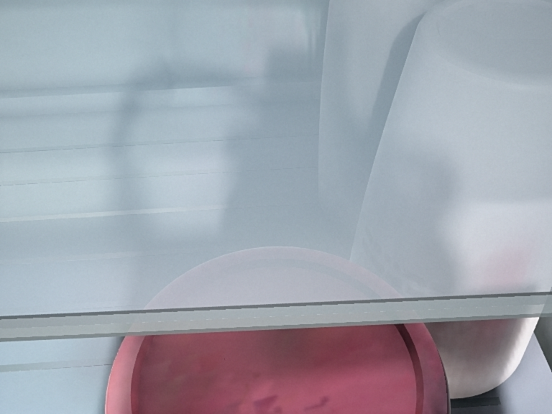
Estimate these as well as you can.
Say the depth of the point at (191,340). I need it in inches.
Roughly 4.2 in from the viewpoint.
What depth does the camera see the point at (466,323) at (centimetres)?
Maybe 18.2 cm.
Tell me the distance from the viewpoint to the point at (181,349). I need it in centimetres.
I'd say 10.5 cm.
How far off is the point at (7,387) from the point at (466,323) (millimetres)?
Just about 173 mm.
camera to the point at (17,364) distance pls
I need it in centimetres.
Approximately 22.7 cm.
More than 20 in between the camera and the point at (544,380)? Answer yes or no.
no
